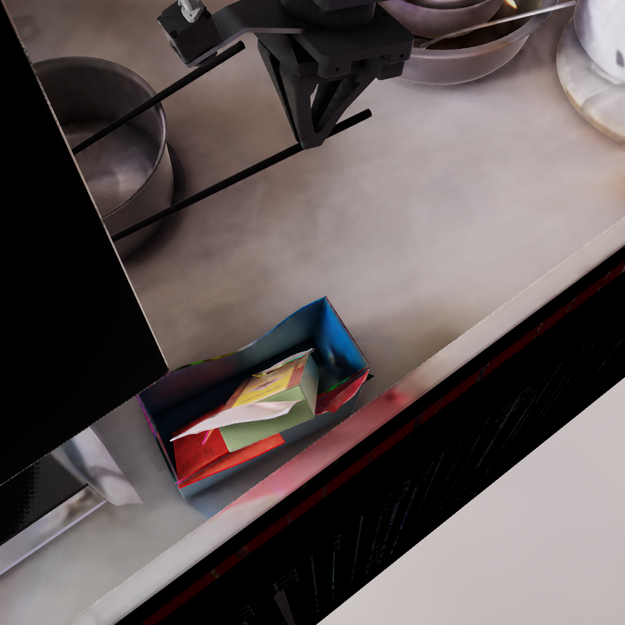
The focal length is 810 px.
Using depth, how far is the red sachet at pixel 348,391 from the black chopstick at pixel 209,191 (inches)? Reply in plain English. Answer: I get 6.5 in.
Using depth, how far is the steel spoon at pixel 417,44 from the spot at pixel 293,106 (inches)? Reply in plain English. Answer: I get 10.2 in.
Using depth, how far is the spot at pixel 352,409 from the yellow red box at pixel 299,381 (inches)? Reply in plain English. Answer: I get 5.4 in.
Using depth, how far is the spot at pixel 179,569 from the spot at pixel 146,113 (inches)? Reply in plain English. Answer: I get 14.1 in.
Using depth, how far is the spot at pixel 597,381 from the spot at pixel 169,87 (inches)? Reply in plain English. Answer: I get 33.9 in.
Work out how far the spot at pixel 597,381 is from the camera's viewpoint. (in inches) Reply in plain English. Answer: Depth: 47.8 in.
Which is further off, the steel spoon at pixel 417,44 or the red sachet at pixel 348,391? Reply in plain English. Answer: The steel spoon sits farther back.
